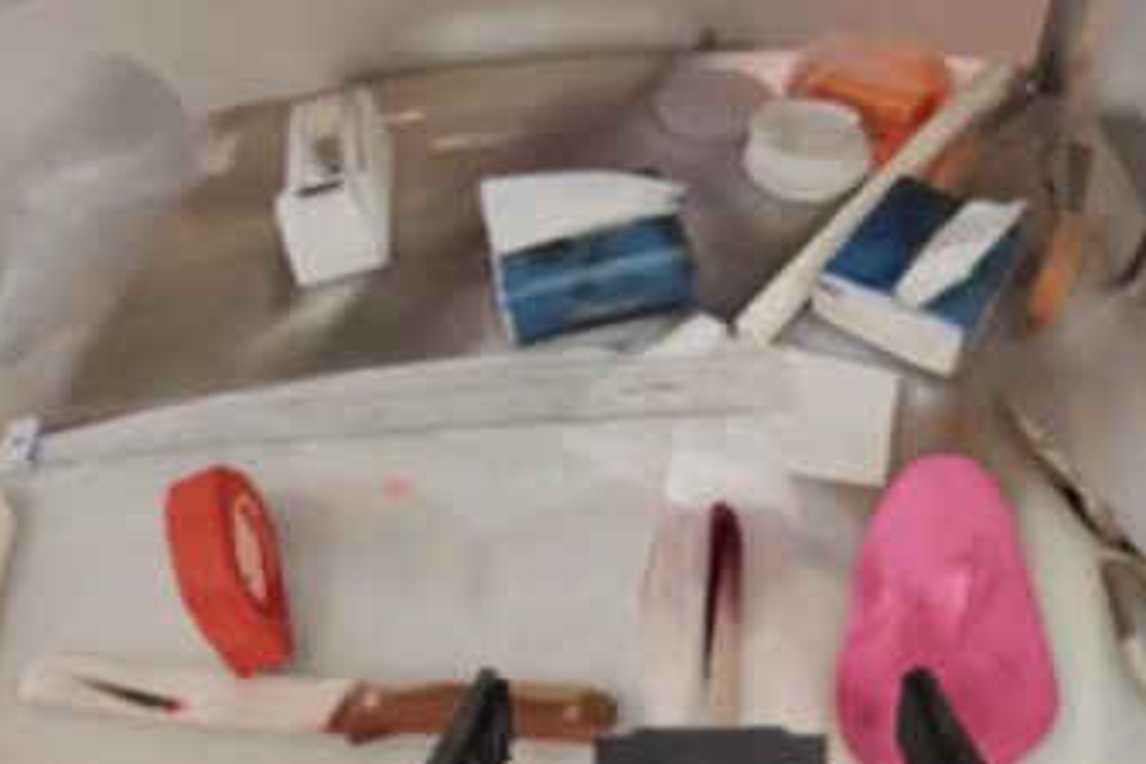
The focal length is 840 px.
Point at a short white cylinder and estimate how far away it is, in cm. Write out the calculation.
Pixel: (823, 162)
Opposite edges: (746, 150), (873, 150)
Size in pixels = 873 − 746 = 127 px
True size ≈ 8.2 cm
Depth = focal length × true size ÷ size in pixels = 840 × 8.2 ÷ 127 = 54.2 cm
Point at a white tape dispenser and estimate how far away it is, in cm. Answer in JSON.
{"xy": [318, 223], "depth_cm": 46.3}
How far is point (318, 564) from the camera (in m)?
0.386
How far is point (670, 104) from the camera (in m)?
0.574
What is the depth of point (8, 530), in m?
0.387
